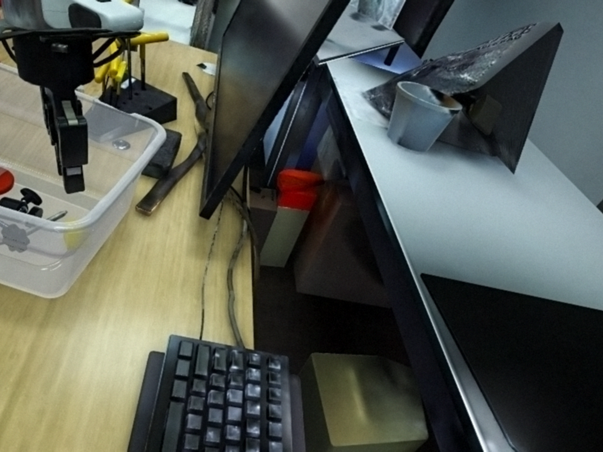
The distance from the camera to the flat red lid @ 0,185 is 60.0 centimeters.
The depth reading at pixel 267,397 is 47.0 centimeters.
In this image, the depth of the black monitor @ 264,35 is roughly 69.3 centimeters.
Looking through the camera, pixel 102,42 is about 109.2 centimeters away.
